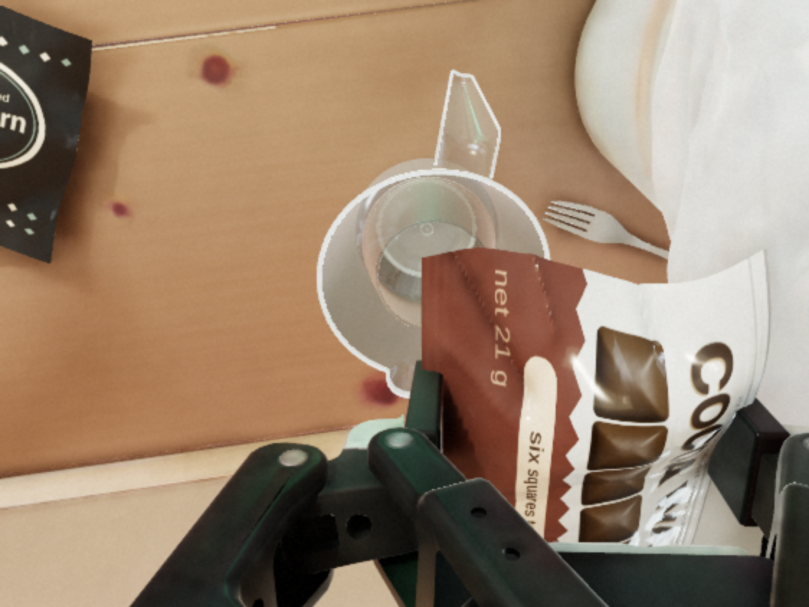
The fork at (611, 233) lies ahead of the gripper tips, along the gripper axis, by 347 mm.
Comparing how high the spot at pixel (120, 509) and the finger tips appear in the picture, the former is lower.
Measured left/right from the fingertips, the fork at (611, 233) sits 93 mm to the right.
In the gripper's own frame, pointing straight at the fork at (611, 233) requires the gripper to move down.
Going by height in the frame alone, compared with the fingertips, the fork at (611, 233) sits higher.
